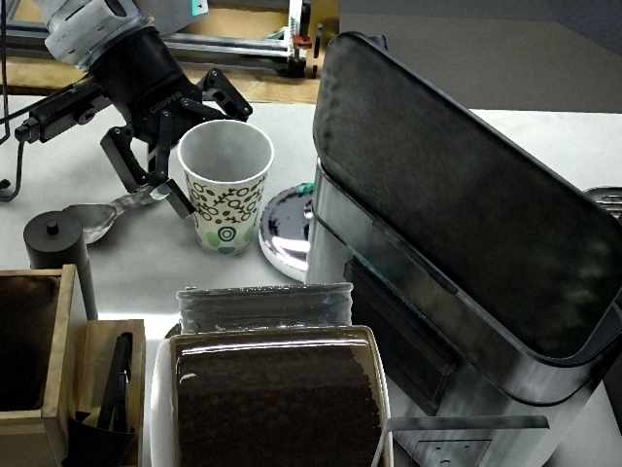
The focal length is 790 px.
Question: For the surface at [120, 358] and the patterned cup at [217, 179], which is farther from the camera?
Answer: the patterned cup at [217, 179]

Question: Where along the depth axis is the surface at [71, 465], counting from the camera?
Answer: about 46.5 cm

Question: Determine whether the surface at [427, 99] is located at a distance greater than 30 cm from the camera. Write 1 for yes and 0 for no.
Answer: 1

Question: Does the surface at [280, 194] lie farther from the camera than the surface at [601, 349]? Write 1 for yes and 0 for no.
Answer: 1

Question: How far off is the surface at [400, 273] from whoever took this picture?
Answer: about 54.4 cm

Question: What's the distance from my viewpoint to the surface at [228, 190]?
Answer: about 70.1 cm

